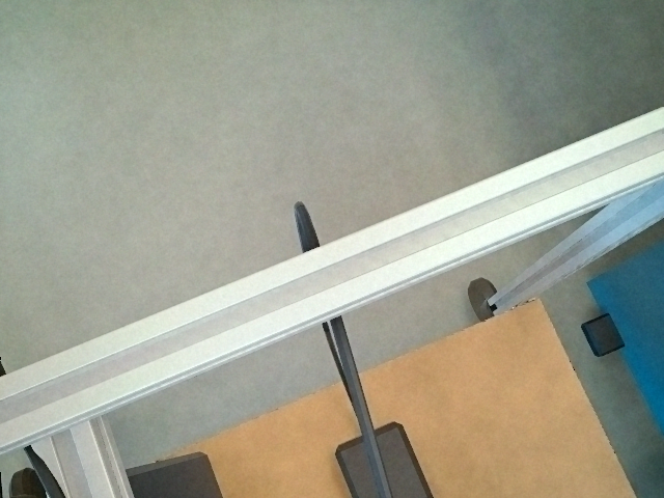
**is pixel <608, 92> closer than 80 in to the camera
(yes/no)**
Yes

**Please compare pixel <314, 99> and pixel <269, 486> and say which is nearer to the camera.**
Pixel <269, 486>

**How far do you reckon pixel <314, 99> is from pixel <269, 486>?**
18.3 in

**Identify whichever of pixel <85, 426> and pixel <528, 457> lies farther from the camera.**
Pixel <528, 457>

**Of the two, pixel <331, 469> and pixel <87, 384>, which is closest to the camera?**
Pixel <87, 384>

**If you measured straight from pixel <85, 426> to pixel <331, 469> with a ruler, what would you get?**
16.4 in

